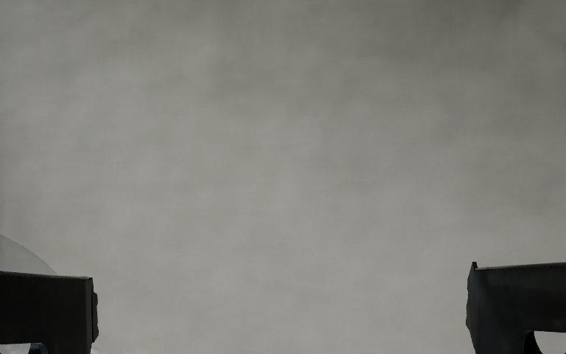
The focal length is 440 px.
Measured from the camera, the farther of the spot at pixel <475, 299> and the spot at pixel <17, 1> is the spot at pixel <17, 1>.
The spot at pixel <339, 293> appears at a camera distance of 231mm.
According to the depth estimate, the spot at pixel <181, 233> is 241mm from the camera.
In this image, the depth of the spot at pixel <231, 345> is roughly 242mm.
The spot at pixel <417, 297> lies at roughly 225mm from the camera.
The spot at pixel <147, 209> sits 243mm from the camera.
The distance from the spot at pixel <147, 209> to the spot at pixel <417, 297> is 151mm.
